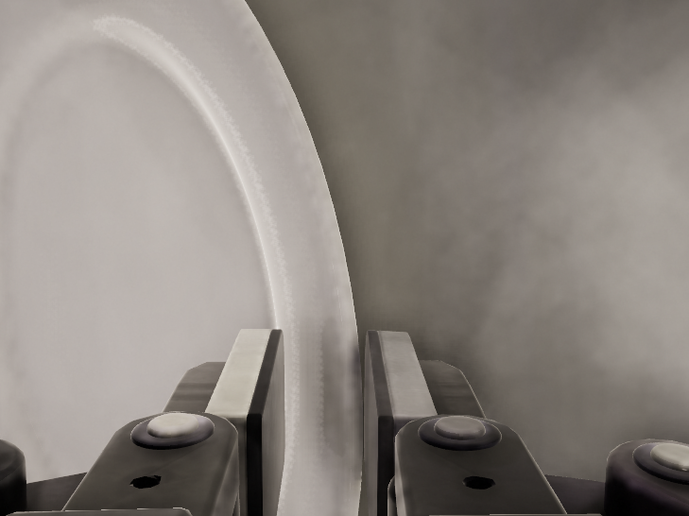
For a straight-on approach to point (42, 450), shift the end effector 8.4 centimetres left and 5.3 centimetres down.
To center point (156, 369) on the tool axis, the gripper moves 4.0 centimetres left and 1.5 centimetres down.
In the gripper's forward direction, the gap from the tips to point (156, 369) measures 5.5 centimetres.
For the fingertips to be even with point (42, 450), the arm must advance 9.4 centimetres.
